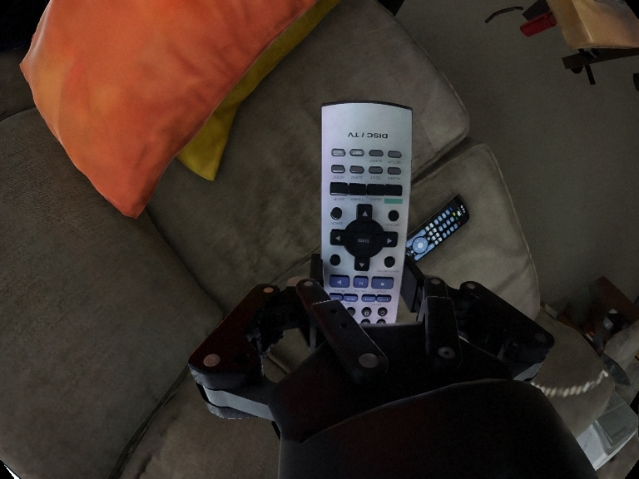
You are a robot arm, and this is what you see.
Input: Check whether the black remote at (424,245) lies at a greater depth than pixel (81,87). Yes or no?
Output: Yes
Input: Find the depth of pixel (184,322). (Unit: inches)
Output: 13.9 inches or so.
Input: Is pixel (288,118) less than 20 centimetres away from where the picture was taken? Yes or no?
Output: No
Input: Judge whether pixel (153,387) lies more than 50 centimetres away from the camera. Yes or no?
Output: No
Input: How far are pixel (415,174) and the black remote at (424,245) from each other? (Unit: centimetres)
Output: My estimate is 11.8 centimetres.
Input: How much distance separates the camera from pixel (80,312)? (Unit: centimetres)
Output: Approximately 22.4 centimetres.
